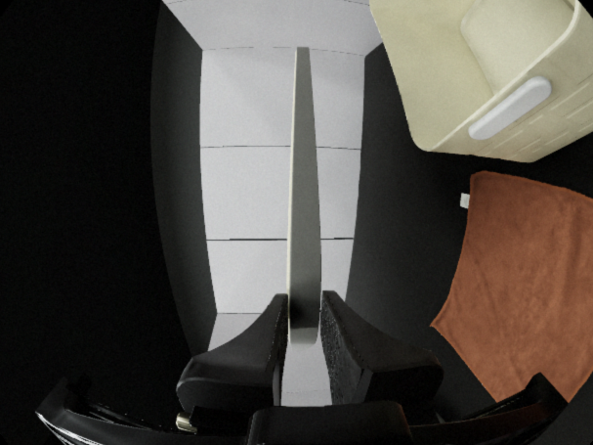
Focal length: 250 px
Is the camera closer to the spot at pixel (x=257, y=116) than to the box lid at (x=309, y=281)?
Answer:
No
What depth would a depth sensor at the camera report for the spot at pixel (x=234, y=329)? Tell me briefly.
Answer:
Approximately 108.0 centimeters.
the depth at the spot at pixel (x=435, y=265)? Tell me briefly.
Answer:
Depth: 49.9 centimeters.
